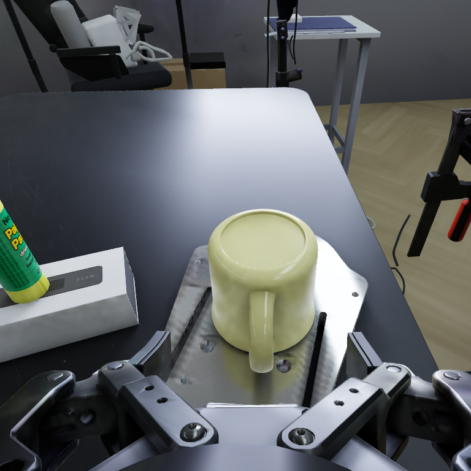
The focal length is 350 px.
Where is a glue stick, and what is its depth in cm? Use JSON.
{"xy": [1, 249], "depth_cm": 26.2}
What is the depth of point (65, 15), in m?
1.45
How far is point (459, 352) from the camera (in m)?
1.13
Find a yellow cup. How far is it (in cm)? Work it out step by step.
Location: (249, 256)
Edges: (263, 208), (263, 372)
Size in pixels = 372 - 208 = 164 px
True size ≈ 12.8 cm
Distance = focal length · true size / size in pixels = 350 · 12.8 / 164 = 27.3 cm
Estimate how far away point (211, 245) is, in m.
0.27
